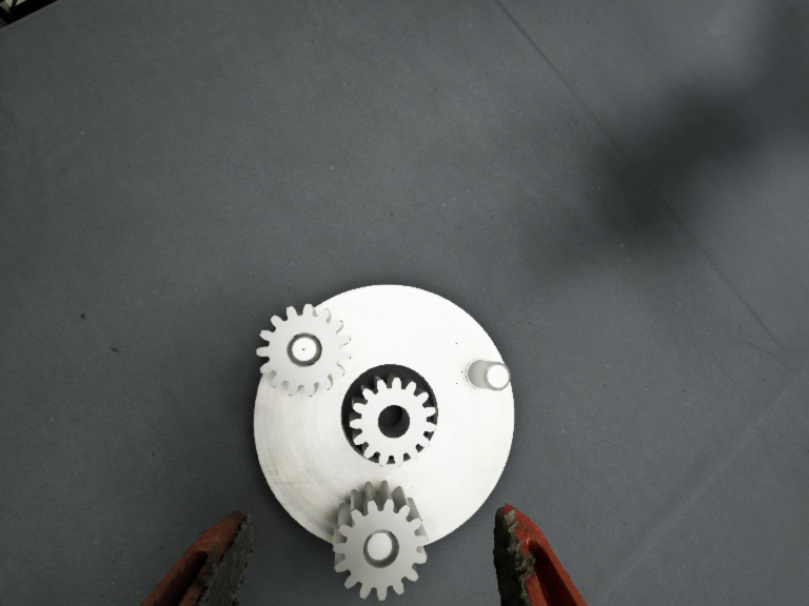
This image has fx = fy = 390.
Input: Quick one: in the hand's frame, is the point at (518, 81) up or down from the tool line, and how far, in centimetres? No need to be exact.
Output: Up: 14 cm
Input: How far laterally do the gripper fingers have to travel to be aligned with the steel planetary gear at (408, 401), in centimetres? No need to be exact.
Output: Right: 1 cm
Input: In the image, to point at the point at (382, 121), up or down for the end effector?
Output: Up
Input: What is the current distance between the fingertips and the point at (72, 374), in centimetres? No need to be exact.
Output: ~19 cm
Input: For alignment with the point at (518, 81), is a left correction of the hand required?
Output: No
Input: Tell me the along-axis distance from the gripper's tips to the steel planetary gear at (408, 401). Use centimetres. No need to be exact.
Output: ~10 cm
